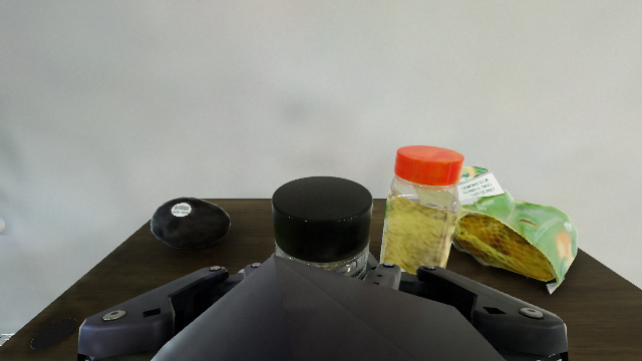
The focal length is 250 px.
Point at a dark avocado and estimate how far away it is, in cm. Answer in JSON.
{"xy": [203, 227], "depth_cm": 30.4}
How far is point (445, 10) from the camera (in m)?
0.457
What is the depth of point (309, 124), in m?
0.530
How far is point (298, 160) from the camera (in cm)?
55.8
